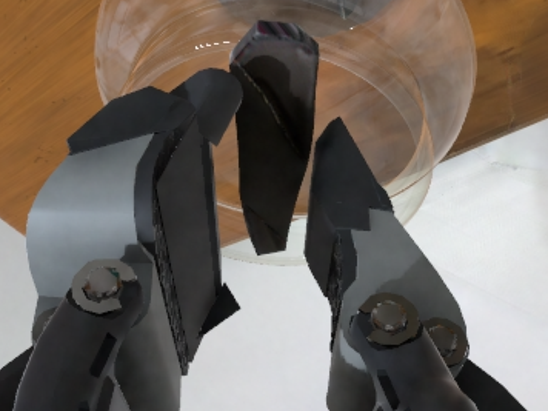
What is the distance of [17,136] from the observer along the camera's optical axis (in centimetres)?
44.2

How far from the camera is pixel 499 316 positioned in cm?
35.3

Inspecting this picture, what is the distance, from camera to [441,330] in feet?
0.290

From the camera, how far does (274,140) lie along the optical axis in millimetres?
121

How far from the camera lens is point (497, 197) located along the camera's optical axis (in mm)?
409

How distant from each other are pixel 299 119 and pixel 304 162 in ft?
0.042

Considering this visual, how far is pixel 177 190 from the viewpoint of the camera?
93 millimetres

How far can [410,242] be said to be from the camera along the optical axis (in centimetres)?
10.3

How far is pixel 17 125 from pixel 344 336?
0.412 meters

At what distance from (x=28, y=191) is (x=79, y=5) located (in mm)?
211

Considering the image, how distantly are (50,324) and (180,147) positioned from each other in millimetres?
33

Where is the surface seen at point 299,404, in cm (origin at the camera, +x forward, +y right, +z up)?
(40.9, 1.8, -14.0)

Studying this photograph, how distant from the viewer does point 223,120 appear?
0.099 m

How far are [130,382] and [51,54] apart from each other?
0.338 m

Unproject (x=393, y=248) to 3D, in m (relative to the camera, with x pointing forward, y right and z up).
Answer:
(0.102, 0.020, -0.008)

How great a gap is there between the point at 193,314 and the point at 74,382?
5.2 centimetres

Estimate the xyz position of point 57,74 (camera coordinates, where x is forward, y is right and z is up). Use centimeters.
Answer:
(38.9, -15.0, 8.9)

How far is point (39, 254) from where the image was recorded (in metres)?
0.085
